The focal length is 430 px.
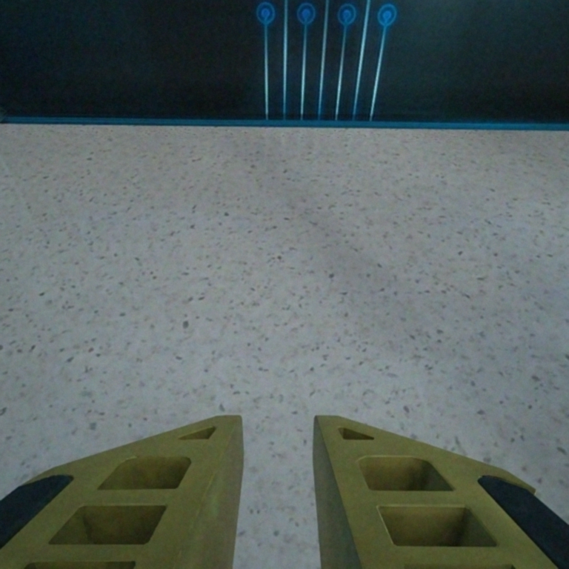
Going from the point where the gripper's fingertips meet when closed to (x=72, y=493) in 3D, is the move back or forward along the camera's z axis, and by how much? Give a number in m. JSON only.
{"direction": "back", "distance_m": 0.035}

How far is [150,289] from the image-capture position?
10.34 inches

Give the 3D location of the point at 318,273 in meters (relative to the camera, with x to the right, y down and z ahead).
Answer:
(0.022, -0.007, 0.274)

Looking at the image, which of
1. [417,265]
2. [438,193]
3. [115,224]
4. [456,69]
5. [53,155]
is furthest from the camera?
[456,69]

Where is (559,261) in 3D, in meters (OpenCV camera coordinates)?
(0.184, -0.016, 0.286)

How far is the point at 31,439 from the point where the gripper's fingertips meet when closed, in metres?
0.160

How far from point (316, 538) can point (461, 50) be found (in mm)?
435

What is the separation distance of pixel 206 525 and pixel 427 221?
11.57 inches

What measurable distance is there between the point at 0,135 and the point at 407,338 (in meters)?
0.402

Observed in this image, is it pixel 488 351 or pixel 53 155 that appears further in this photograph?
pixel 53 155

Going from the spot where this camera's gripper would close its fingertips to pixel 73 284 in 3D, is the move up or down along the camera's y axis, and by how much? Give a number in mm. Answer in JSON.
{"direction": "up", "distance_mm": 32}

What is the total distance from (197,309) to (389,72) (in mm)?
323

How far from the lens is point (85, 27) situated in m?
0.394

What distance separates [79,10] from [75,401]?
1.183ft

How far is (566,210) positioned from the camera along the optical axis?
327 mm

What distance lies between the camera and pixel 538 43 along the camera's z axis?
0.407 metres

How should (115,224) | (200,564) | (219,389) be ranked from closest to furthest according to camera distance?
(200,564), (219,389), (115,224)

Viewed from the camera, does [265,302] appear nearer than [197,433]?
No

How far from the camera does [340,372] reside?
0.223 metres

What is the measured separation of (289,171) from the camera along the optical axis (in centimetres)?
36.0

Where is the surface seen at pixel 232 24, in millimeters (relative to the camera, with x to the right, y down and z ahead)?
(-48, -239, 393)

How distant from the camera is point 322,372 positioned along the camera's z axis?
22.3 centimetres

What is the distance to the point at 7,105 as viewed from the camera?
44.5cm

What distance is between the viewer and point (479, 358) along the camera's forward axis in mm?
230

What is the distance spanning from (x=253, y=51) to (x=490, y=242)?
11.13 inches

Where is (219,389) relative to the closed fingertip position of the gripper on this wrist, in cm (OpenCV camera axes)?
(-3.0, 2.1, 12.6)

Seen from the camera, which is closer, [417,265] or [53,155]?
[417,265]
